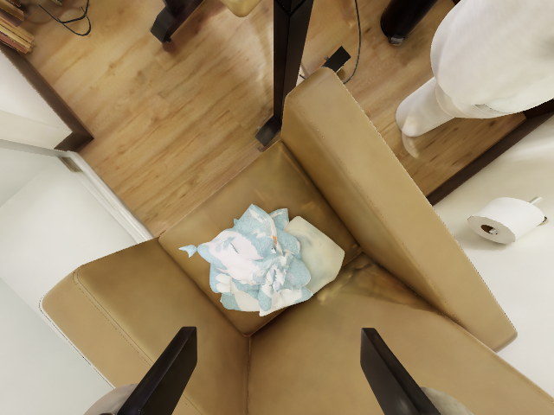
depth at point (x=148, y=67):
934 millimeters
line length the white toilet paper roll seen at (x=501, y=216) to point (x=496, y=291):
232 millimeters
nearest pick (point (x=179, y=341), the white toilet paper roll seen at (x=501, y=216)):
point (x=179, y=341)
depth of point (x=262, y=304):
436 millimeters
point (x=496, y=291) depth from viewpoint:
470 millimeters
